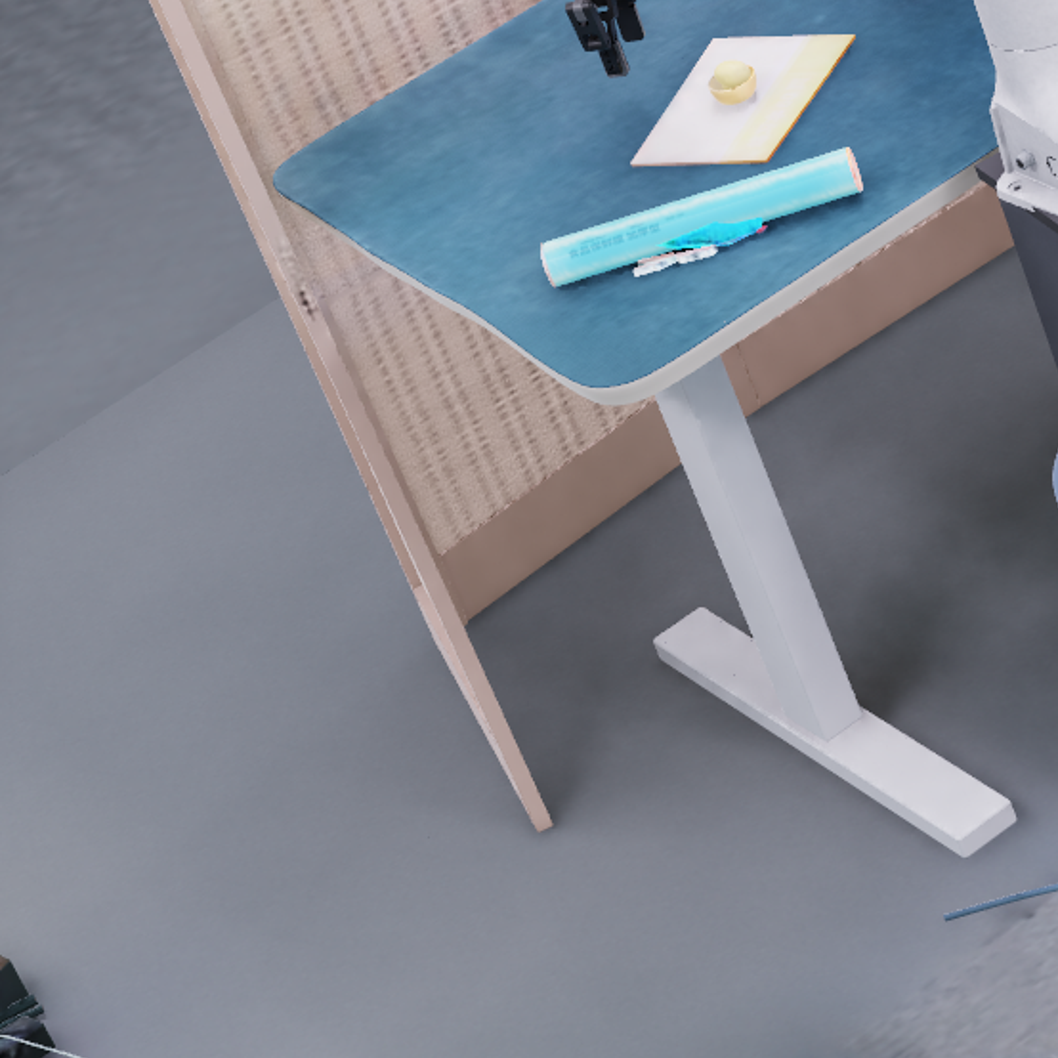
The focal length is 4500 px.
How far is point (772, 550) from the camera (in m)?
4.526
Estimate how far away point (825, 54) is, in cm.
431.1
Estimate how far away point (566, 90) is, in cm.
443.3
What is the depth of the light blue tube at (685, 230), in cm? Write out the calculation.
Real size ≈ 29.9 cm
Edge pixels: (546, 274), (858, 176)
Apparent size = √((858 − 546)² + (274 − 176)²) = 327 px
Depth = focal length × real size ÷ apparent size = 4500 × 29.9 ÷ 327 = 411.5 cm
